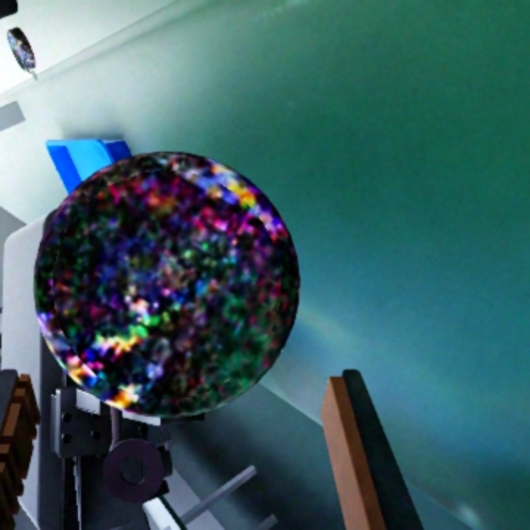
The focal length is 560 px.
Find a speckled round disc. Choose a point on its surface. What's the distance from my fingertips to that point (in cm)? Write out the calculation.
Where the fingertips would meet: pixel (180, 394), depth ≈ 13.2 cm
Speckled round disc: pixel (128, 259), depth ≈ 15.5 cm
Ahead = object depth - fingertip depth = 15.5 - 13.2 = 2.3 cm
Right of the fingertips ≈ -1.4 cm
Down from the fingertips ≈ -3.2 cm
Distance = √(ahead² + right² + down²) = √(2.3² + (-1.4)² + (-3.2)²) = 4.2 cm
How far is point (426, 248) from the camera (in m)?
0.39
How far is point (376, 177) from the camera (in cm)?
40.2
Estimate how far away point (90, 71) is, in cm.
80.8
